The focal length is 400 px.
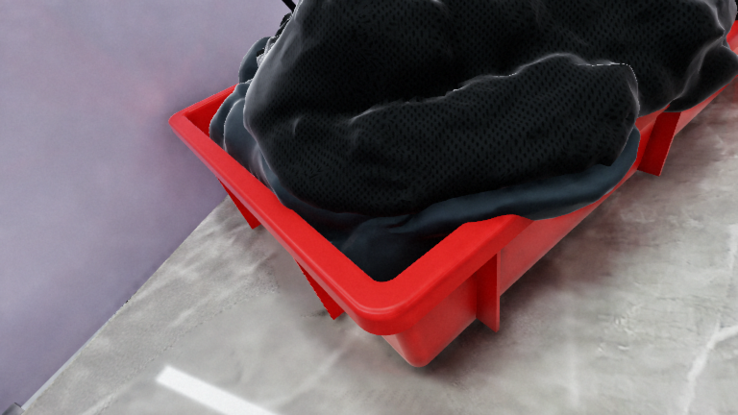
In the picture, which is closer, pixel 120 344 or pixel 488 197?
pixel 488 197

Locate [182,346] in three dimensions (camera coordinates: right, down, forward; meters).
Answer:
(-0.115, 0.085, 0.245)

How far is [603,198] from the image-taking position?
0.25 meters

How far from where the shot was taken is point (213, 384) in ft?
0.72

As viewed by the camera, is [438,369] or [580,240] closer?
[438,369]

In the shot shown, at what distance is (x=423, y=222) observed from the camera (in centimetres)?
15.8

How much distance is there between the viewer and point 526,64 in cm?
16.6

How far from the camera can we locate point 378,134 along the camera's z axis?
15.7cm

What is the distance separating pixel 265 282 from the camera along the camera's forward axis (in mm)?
270

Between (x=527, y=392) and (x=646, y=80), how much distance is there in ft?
0.47

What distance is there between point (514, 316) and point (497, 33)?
5.38 inches

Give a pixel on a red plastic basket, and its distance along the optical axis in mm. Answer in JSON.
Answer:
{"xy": [394, 311], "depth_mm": 131}

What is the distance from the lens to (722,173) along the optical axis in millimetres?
247

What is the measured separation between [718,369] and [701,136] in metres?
0.18

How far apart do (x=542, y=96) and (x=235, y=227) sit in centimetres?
25.4

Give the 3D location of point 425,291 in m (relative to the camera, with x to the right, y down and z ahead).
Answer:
(0.019, 0.028, 0.134)

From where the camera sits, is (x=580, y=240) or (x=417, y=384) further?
(x=580, y=240)

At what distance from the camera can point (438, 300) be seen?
139mm
